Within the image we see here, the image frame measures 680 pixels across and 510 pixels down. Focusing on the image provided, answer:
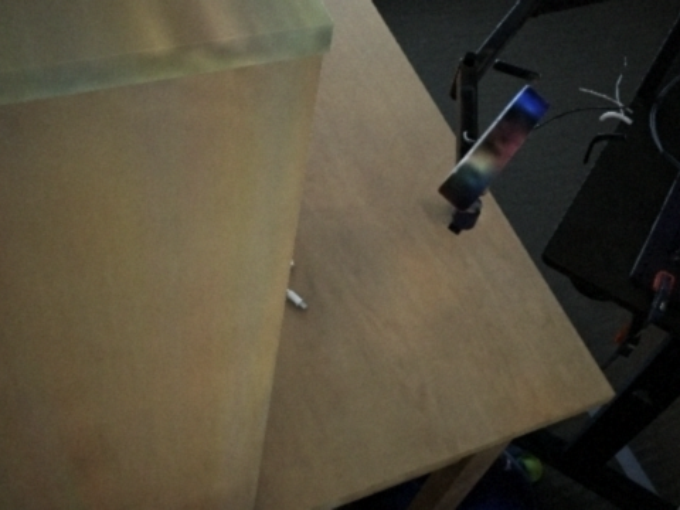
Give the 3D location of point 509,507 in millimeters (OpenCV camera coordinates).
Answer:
(376, 562, 1736)

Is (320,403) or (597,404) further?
(597,404)

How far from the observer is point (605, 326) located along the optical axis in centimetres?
214.4

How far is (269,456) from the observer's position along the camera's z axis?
3.309 ft

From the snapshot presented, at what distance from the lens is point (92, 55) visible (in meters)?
0.314

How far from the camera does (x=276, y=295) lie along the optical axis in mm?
527

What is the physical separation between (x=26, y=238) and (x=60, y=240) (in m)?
0.016

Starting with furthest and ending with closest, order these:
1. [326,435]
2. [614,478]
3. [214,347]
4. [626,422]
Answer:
[614,478] > [626,422] > [326,435] > [214,347]

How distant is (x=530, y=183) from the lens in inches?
95.08

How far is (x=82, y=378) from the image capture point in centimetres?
51.7

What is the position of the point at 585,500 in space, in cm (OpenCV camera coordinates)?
(58.3, 58.4, 184.7)

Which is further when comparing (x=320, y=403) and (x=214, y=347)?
(x=320, y=403)

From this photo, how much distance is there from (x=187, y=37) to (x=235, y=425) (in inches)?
16.87

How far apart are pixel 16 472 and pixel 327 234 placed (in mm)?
700

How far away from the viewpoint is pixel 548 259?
4.170ft

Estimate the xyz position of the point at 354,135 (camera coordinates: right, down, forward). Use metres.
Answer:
(0.026, -0.207, 1.357)

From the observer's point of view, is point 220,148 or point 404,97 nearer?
point 220,148

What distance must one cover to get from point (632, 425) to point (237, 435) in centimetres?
111.9

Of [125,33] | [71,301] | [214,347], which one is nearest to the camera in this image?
[125,33]

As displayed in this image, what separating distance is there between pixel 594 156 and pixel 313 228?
158.3 cm

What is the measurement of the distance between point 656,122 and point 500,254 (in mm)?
501

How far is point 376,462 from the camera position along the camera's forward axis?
1023 mm

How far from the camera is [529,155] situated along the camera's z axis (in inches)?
97.85
